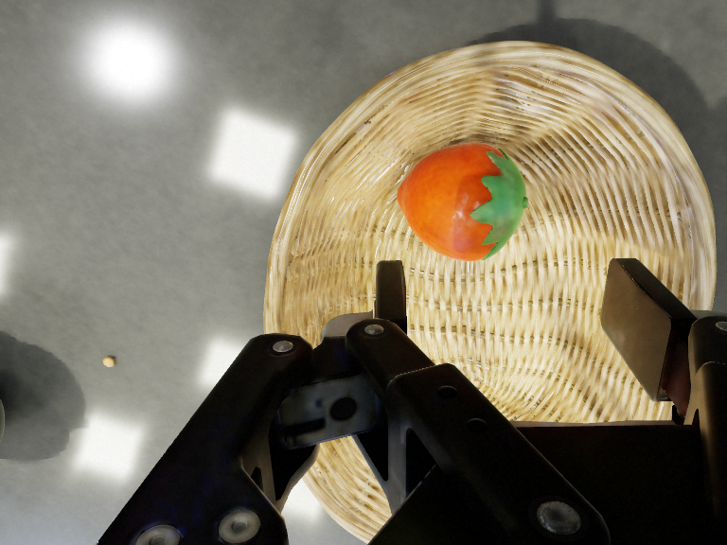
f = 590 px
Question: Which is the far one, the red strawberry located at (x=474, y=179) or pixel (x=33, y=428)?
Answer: Pixel (x=33, y=428).

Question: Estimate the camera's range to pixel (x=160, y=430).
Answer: 31.1 centimeters.

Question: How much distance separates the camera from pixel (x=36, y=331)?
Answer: 28.8 centimeters.

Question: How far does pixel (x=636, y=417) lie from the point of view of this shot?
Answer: 24.6 centimeters.

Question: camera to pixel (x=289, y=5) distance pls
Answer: 22.3 centimeters.

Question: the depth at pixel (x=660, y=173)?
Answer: 19.6 centimeters.

